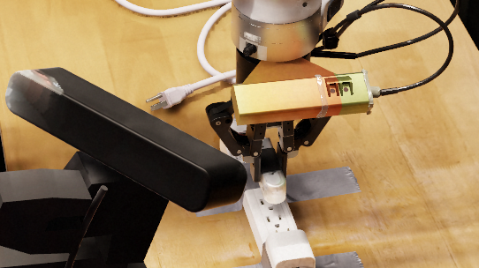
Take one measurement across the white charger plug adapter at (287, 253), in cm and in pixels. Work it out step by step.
Real span ≈ 4.5 cm
Edge pixels: (269, 260), (311, 246)
Apparent span = √((311 − 269)² + (260 − 246)²) = 44 px
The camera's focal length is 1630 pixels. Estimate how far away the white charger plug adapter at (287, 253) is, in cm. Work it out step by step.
Depth = focal length × real span ÷ apparent span = 1630 × 4.5 ÷ 44 = 166.7 cm
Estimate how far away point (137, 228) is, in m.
1.10
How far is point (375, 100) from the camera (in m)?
1.93
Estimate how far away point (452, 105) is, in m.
1.92
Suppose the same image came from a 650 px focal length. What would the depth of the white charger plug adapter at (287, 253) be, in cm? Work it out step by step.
Depth = focal length × real span ÷ apparent span = 650 × 4.5 ÷ 44 = 66.5 cm
